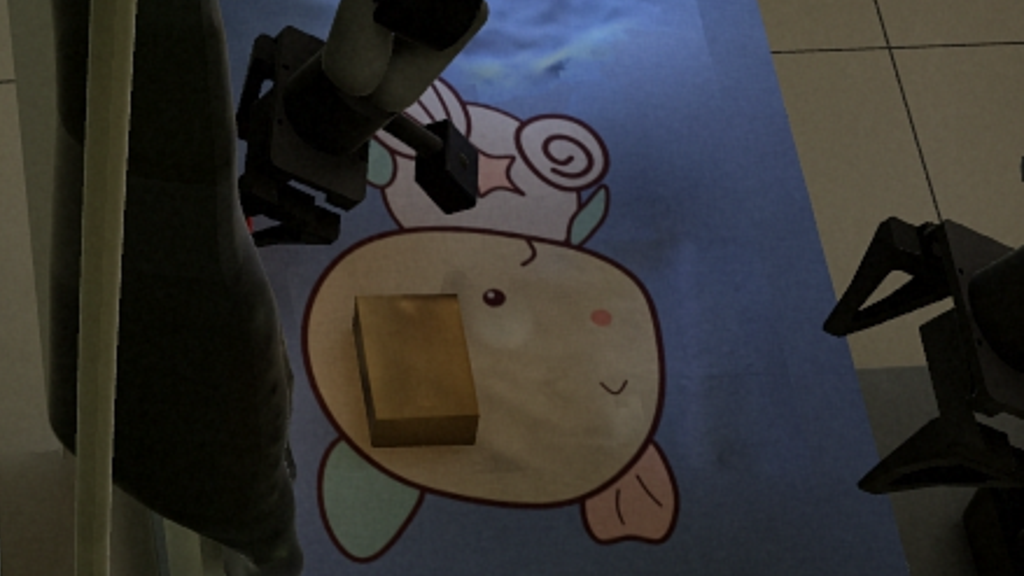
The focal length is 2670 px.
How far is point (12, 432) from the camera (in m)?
2.406
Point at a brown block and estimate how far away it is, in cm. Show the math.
Pixel: (402, 383)
Endpoints: (404, 294), (427, 445)
Size in pixels = sqrt((427 - 404)**2 + (445 - 294)**2) = 153 px
Actual size ~ 9.3 cm
Depth = focal length * actual size / size in pixels = 2670 * 9.3 / 153 = 162.3 cm
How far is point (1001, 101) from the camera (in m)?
2.711
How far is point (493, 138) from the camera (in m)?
1.716
